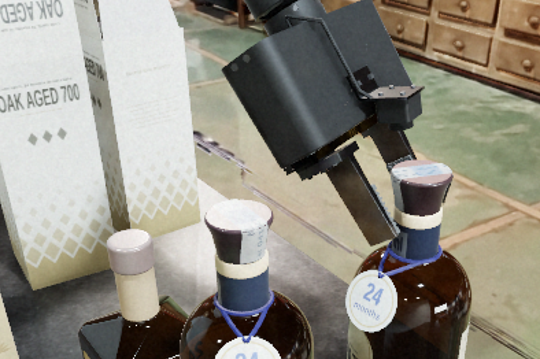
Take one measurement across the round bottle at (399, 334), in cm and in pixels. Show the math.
True size ≈ 9.0 cm
Edges: (348, 334), (467, 336)
Apparent size = √((467 − 348)² + (336 − 334)²) = 119 px
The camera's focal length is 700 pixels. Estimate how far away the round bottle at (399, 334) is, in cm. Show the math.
Distance from the camera = focal length × true size ÷ apparent size = 700 × 9.0 ÷ 119 = 52.9 cm
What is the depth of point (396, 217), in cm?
49.5
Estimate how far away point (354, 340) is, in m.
0.540
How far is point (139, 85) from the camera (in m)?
0.795
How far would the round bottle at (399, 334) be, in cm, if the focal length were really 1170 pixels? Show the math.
Distance from the camera = focal length × true size ÷ apparent size = 1170 × 9.0 ÷ 119 = 88.5 cm
